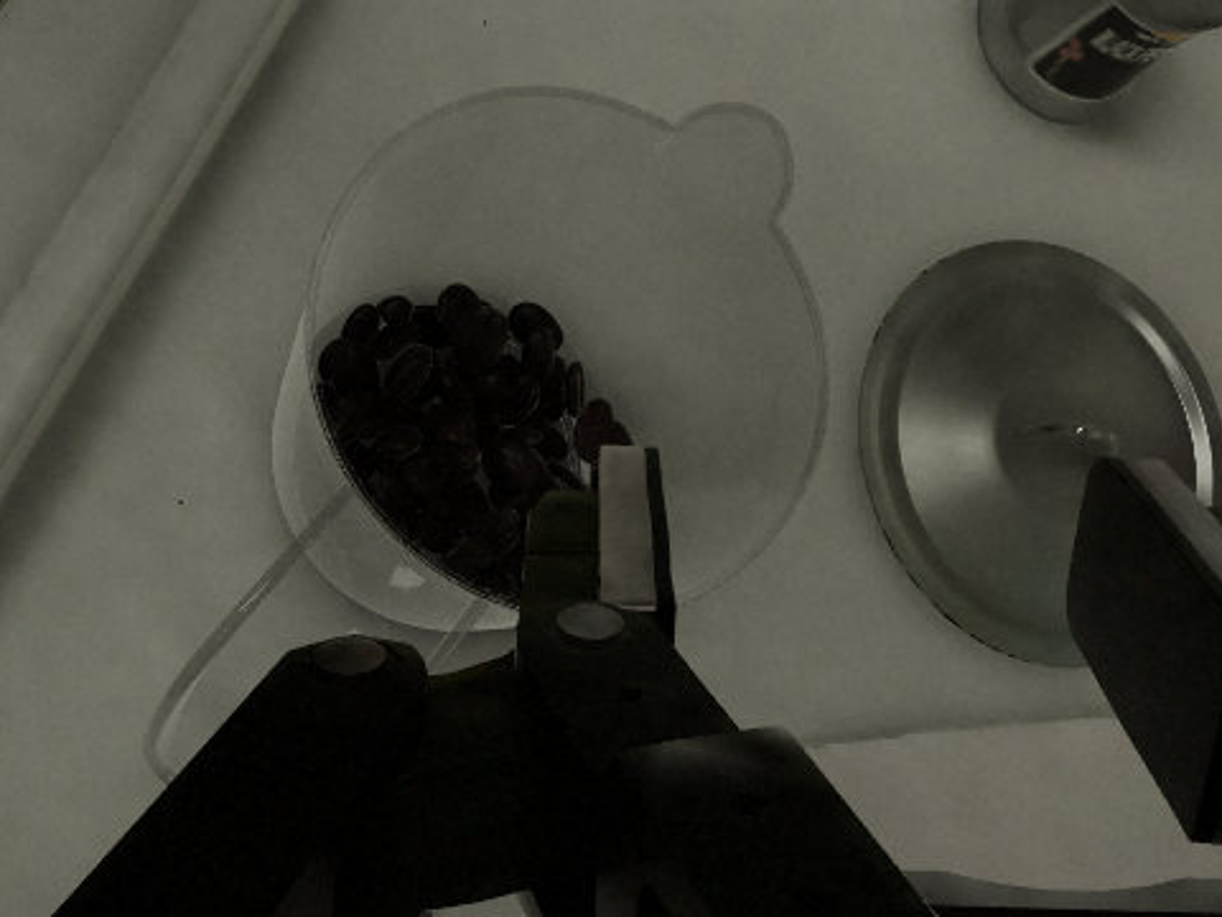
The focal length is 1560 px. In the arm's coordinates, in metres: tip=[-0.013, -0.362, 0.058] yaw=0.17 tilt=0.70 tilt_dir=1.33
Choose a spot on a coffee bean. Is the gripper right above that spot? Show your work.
Coffee bean: at (490, 322)
Where the gripper would land: (618, 610)
Error right in the picture ≈ -0.009 m
Error up in the picture ≈ 0.058 m
Picture right, in the arm's axes = (cos(yaw), sin(yaw)) = (cos(0.17), sin(0.17)) = (0.986, 0.169)
Picture up, in the arm's axes = (-sin(yaw), cos(yaw)) = (-0.169, 0.986)
Move = error right × picture right + error up × picture up = -0.009 × (0.986, 0.169) + 0.058 × (-0.169, 0.986) = (-0.019, 0.056) m
Goal = tip + move = (-0.013, -0.362) + (-0.019, 0.056) = (-0.032, -0.306) m
Length of the move = √((-0.019)² + 0.056²) = 0.059 m
Lined up (within 0.02 m)? 0.059 ≥ 0.02, so no
